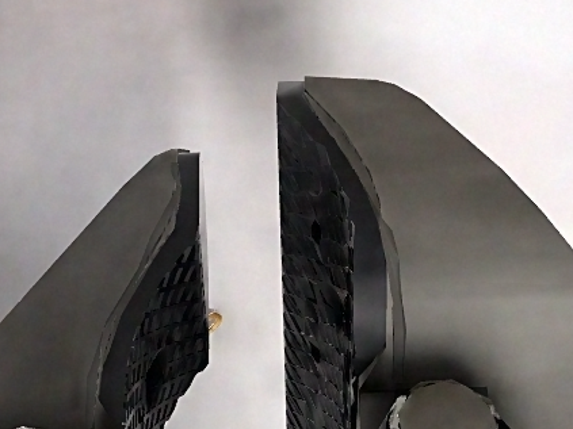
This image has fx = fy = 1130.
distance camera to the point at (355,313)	87 mm
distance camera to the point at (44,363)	101 mm
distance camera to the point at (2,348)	103 mm
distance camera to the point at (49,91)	183 mm
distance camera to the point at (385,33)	176 mm
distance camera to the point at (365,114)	96 mm
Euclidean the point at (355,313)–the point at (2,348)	35 mm
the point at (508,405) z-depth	91 mm
